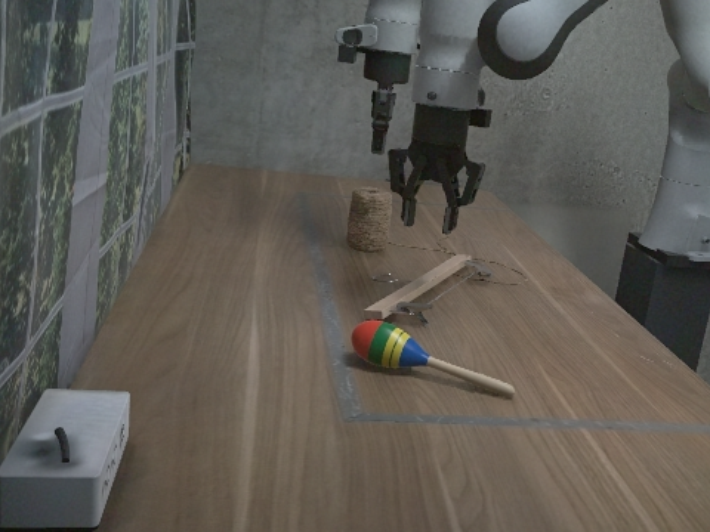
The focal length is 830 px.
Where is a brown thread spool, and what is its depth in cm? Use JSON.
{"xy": [376, 204], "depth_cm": 136.5}
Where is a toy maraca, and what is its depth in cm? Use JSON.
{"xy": [370, 343], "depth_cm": 92.9}
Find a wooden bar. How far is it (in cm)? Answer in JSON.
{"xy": [416, 287], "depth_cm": 119.0}
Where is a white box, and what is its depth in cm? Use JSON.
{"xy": [33, 495], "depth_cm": 58.3}
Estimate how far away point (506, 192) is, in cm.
212.2
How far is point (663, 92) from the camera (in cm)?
212.0
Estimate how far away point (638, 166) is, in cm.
217.0
